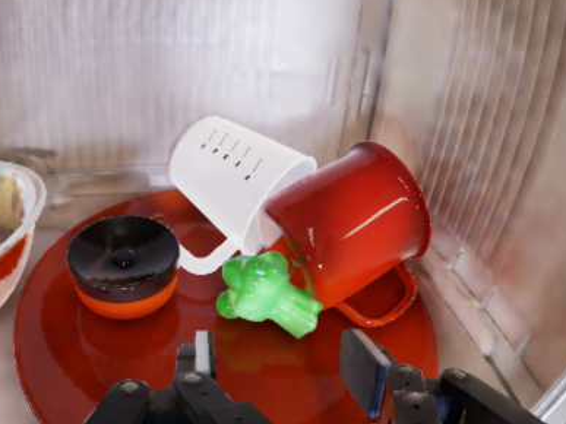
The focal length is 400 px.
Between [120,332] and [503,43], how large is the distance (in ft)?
0.904

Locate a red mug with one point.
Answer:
(370, 237)

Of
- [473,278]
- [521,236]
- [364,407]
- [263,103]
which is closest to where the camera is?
[364,407]

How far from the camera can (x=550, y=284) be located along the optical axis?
0.170 m

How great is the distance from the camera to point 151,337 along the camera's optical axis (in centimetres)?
20.9

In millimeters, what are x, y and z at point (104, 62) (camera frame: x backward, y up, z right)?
(-263, 115, -127)

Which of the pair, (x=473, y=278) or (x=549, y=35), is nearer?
(x=549, y=35)

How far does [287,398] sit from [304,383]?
0.014 meters

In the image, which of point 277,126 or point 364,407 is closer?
point 364,407

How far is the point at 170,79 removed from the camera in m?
0.286

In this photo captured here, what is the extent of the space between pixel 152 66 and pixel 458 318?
0.273 metres

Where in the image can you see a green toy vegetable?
(263, 275)

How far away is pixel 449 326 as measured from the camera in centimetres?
23.6

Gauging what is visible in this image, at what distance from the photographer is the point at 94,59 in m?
0.260

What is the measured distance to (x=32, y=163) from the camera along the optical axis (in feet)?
0.926

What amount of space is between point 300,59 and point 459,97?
0.423 feet

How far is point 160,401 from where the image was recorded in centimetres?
10.3

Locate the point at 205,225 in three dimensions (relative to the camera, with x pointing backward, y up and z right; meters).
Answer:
(-0.311, -0.011, -0.061)

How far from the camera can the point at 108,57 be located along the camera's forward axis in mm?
264
